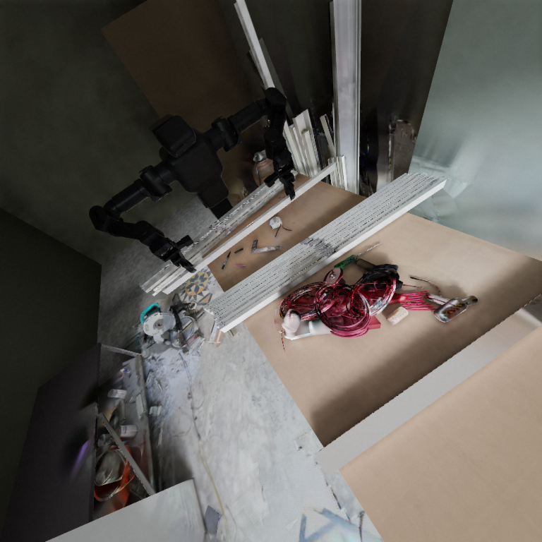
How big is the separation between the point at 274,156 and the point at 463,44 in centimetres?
79.3

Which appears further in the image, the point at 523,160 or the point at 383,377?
the point at 523,160

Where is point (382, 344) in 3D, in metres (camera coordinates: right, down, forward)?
(0.398, 0.262, 0.705)

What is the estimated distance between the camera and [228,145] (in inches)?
42.12

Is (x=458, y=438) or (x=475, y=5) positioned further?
(x=475, y=5)

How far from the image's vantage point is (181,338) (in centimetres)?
214.3

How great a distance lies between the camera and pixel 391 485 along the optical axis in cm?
52.3

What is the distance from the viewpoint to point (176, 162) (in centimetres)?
96.9

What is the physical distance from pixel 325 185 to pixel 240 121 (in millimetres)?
631

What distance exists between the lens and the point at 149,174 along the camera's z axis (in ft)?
3.173

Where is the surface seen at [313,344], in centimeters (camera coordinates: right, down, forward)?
(17.1, 29.2, 78.7)

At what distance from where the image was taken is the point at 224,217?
1380 millimetres

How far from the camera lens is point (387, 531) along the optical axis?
1.595 feet

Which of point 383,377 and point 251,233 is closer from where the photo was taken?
point 383,377

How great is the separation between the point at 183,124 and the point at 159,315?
5.477 ft

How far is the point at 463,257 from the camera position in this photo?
767 mm

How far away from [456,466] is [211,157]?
4.777 feet

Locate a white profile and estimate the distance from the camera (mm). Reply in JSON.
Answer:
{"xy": [286, 200], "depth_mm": 1199}

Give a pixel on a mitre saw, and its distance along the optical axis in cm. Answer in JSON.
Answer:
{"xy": [181, 323], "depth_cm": 225.1}
